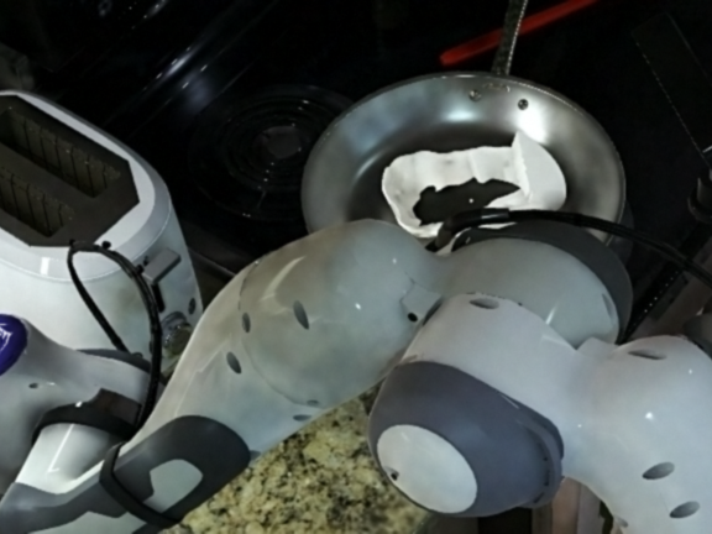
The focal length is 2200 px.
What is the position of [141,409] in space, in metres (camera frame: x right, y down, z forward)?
(-0.156, 0.104, 1.600)

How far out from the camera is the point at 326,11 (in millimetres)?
2372

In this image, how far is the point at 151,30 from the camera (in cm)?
226.9

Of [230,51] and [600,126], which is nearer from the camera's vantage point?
[600,126]

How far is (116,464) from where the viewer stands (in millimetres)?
1485

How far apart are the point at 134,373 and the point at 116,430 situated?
0.183 ft

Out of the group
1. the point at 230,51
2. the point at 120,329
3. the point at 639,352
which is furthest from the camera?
the point at 230,51

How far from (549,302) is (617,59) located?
999 mm

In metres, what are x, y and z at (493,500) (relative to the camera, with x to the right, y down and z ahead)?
(0.081, 0.137, 1.296)

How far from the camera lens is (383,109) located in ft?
7.229

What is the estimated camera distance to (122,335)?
203.8 centimetres

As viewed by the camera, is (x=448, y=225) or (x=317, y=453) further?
(x=317, y=453)

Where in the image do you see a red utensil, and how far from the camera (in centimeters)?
(475, 46), 230.6 centimeters

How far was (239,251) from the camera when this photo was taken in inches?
84.80

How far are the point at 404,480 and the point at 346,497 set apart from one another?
28.59 inches

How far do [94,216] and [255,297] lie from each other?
24.90 inches

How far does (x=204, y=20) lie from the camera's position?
92.20 inches

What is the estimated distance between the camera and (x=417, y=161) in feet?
7.161
